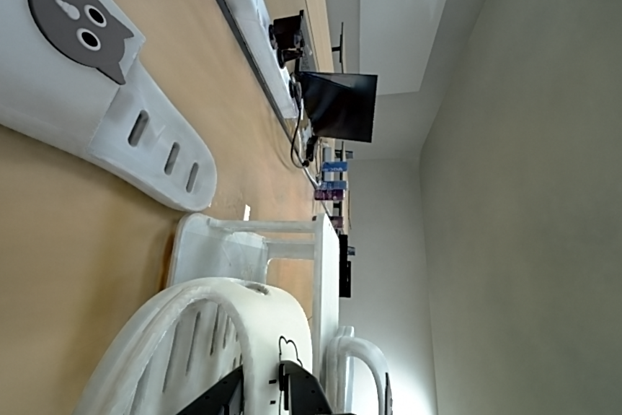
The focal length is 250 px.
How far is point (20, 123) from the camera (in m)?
0.13
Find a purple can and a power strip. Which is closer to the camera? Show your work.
Purple can: pixel (331, 195), depth ≈ 108.1 cm
Power strip: pixel (287, 31), depth ≈ 41.1 cm
Depths: 41.1 < 108.1
Closer to the camera: power strip
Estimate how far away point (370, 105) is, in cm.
78.8
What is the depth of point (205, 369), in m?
0.14
